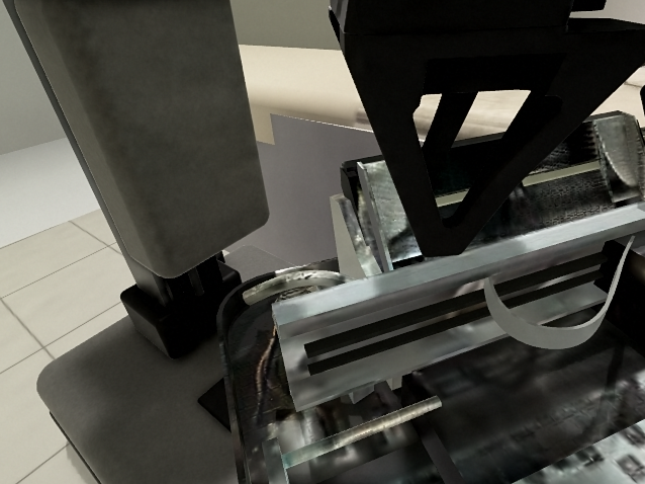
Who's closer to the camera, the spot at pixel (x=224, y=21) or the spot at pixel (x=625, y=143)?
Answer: the spot at pixel (x=625, y=143)
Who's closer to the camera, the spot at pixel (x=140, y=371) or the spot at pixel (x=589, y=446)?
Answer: the spot at pixel (x=589, y=446)
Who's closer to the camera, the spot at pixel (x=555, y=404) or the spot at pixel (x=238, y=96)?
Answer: the spot at pixel (x=555, y=404)
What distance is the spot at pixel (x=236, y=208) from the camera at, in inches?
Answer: About 18.8 inches from the camera.
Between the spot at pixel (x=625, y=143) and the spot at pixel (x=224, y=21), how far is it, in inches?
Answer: It's about 14.9 inches.
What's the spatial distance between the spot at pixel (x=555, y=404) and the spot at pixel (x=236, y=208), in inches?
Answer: approx 15.2 inches
